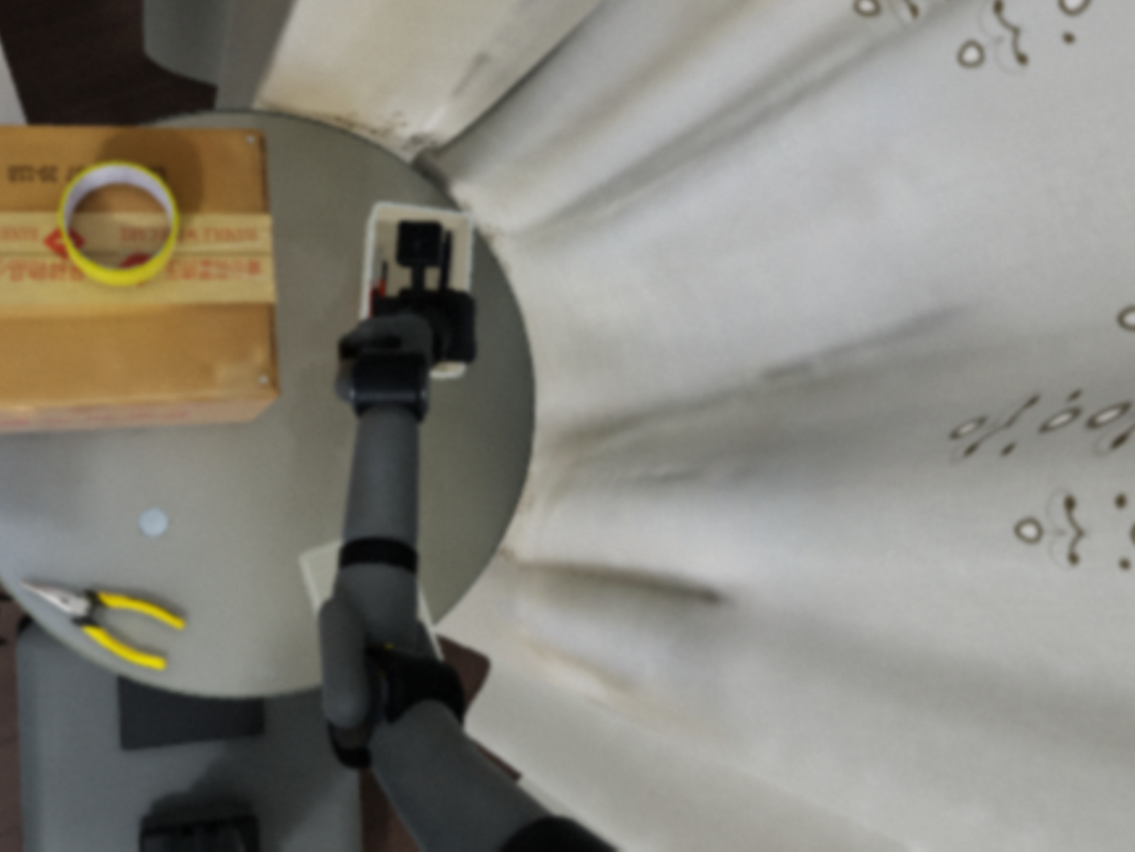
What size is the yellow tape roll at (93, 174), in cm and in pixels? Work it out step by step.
Actual span ≈ 9.1 cm
Edges: (117, 163), (117, 285)
Apparent span = 285 - 163 = 122 px
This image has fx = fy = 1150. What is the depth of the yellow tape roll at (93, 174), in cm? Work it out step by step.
Distance from the camera = focal length × actual span / apparent span = 1150 × 9.1 / 122 = 85.8 cm
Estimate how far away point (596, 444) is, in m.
1.087
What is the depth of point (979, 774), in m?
0.517
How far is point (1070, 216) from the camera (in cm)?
51.3
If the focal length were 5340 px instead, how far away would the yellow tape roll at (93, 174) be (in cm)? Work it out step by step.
Distance from the camera = focal length × actual span / apparent span = 5340 × 9.1 / 122 = 398.3 cm
